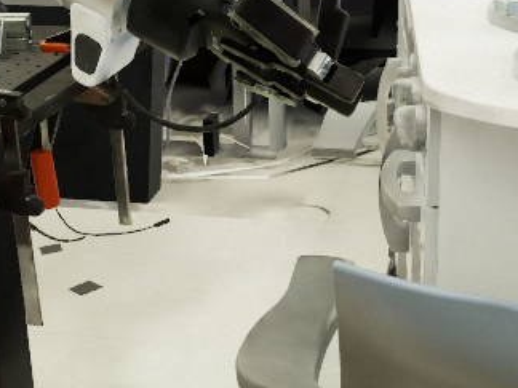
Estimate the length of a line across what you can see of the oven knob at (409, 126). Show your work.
Real span ≈ 3.3 cm
Endpoints: (409, 105), (409, 151)
Apparent span = 151 - 105 = 46 px
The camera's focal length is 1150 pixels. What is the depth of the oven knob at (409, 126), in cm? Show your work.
Depth = focal length * real span / apparent span = 1150 * 3.3 / 46 = 82.5 cm
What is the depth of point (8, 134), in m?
1.11
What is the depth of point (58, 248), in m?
2.69
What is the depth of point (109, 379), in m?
2.12
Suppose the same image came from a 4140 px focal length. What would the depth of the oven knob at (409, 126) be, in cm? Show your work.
Depth = focal length * real span / apparent span = 4140 * 3.3 / 46 = 297.0 cm
